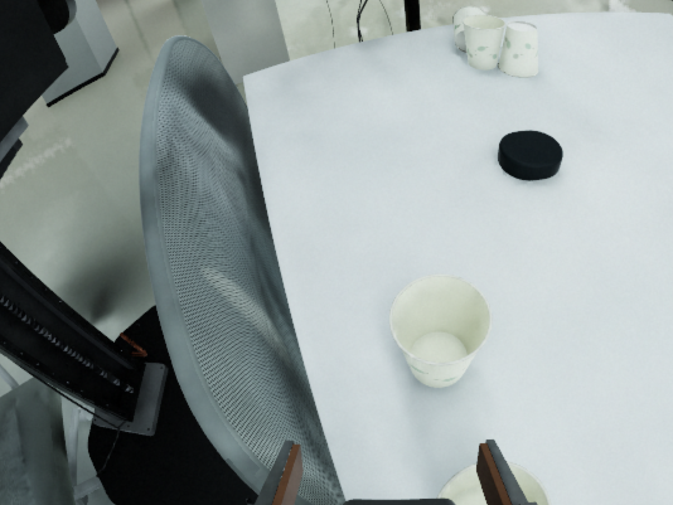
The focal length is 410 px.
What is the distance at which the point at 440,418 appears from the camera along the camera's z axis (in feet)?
1.02

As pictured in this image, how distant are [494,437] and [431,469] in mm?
58

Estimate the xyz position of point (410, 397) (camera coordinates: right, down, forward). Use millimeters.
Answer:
(61, 124, 330)

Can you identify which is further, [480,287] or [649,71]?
[649,71]

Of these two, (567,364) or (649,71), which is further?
(649,71)

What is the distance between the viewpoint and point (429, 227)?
438 mm

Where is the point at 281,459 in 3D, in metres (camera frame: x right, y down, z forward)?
(-0.023, 0.080, 0.145)

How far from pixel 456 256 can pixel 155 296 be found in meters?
0.29

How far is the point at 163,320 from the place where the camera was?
0.26 meters

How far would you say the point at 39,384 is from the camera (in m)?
0.81

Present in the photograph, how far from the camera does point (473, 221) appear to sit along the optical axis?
0.43 metres

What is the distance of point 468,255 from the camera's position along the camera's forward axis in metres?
0.41

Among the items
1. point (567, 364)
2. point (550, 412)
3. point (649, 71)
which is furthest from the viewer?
point (649, 71)

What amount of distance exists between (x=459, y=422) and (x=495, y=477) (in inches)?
7.77

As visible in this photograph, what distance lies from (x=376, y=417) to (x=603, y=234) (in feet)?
1.03

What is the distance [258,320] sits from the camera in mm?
392

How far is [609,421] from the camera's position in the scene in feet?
0.90
